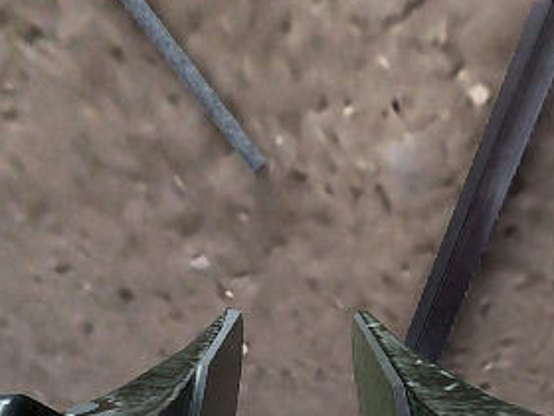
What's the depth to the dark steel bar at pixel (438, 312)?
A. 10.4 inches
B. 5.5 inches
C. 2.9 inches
A
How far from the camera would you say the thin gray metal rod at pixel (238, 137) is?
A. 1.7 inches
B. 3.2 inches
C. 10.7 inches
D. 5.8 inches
C
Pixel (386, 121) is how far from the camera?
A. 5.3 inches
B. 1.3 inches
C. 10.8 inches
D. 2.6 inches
C
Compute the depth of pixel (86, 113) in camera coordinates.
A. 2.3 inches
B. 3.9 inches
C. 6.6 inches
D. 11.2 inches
D
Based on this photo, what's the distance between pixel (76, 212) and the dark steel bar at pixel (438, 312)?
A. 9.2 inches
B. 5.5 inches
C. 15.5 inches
A
